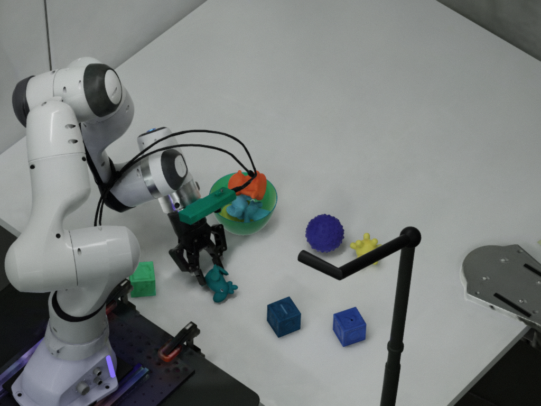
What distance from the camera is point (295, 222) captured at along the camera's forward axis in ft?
15.215

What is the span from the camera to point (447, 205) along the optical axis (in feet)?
15.353

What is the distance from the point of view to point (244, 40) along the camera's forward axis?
16.498 ft

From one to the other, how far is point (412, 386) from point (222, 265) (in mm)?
499

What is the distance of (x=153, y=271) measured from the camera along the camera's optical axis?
14.645 feet

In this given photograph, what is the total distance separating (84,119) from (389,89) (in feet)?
3.719

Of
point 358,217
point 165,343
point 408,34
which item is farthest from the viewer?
point 408,34

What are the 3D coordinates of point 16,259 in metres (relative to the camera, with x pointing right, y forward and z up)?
(-0.476, 3.871, -0.105)

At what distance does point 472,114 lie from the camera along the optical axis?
4.873 metres

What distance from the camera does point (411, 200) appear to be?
15.382 ft

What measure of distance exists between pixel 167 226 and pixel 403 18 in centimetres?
88.5

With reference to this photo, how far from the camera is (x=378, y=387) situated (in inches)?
170.62

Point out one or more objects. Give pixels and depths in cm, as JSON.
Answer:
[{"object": "teal toy", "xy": [221, 295], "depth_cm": 446.6}, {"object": "dark blue cube", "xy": [287, 310], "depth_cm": 439.9}, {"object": "purple ball", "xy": [319, 236], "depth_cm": 452.2}]

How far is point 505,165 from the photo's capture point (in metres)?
4.766

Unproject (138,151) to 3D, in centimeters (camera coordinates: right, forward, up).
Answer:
(-30.5, 477.4, 11.8)

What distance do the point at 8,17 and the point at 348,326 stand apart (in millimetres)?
1004

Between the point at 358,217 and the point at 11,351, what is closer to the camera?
the point at 11,351
